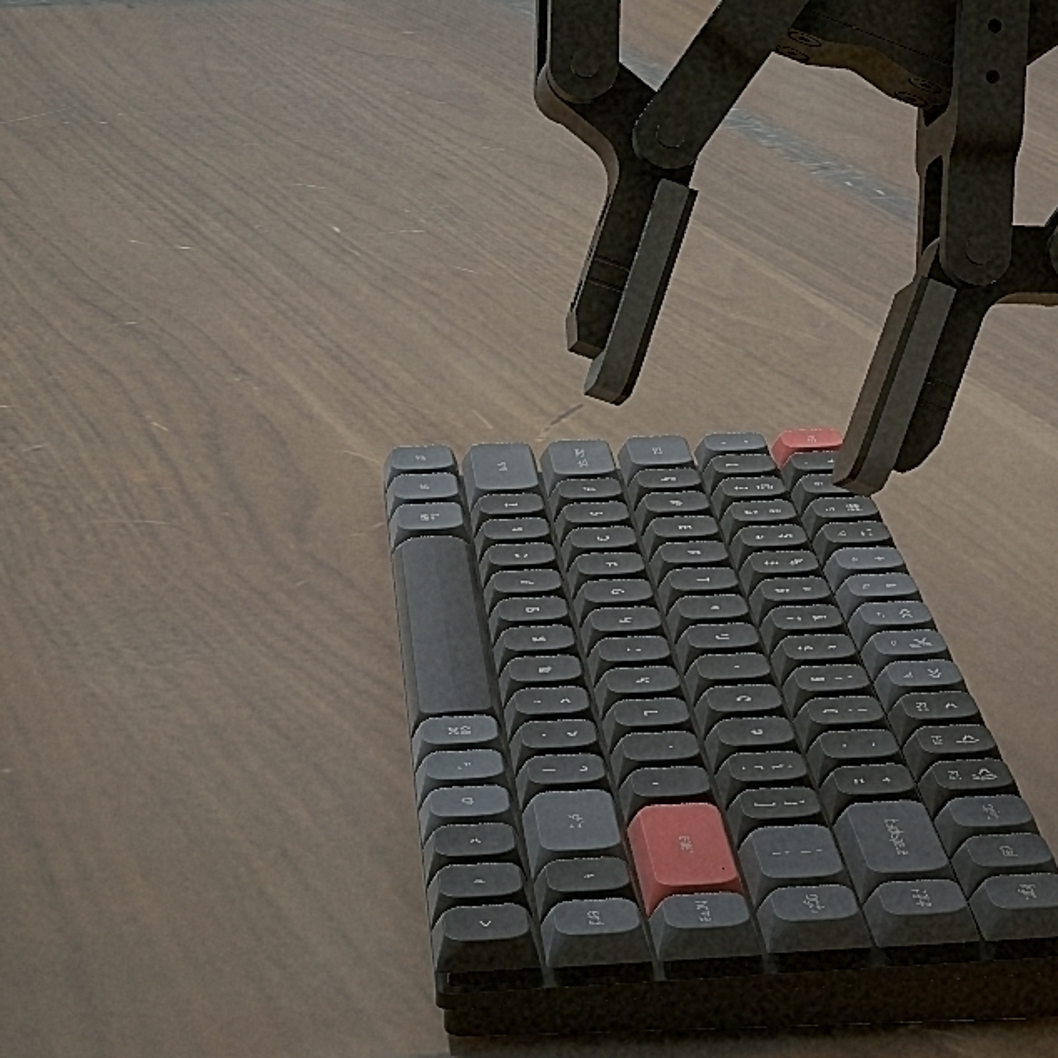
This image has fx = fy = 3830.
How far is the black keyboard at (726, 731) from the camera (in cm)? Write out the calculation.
Physical span ≈ 11.4 cm
Edges: (409, 745), (984, 721)
Span in pixels = √((984 - 409)² + (745 - 721)²) = 576 px
Distance from the camera = focal length × physical span / span in pixels = 3830 × 11.4 / 576 = 75.8 cm
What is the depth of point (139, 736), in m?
0.800
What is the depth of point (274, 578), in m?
0.901
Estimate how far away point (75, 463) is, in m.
0.983
